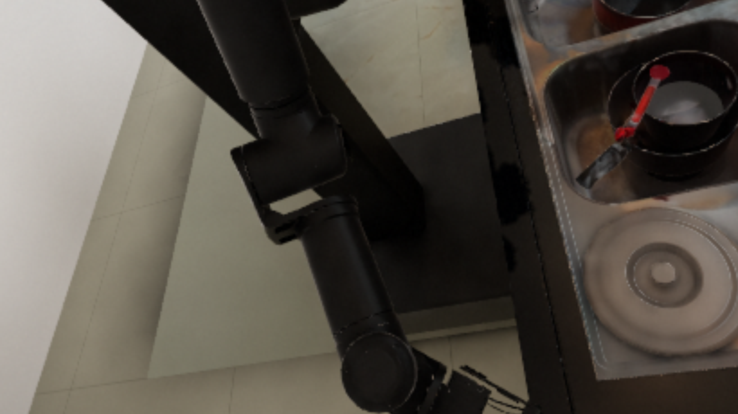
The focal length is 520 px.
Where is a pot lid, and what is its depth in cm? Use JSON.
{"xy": [656, 272], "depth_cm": 64.0}
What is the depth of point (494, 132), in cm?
81.6
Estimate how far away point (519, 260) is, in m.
0.694
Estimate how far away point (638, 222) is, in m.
0.692
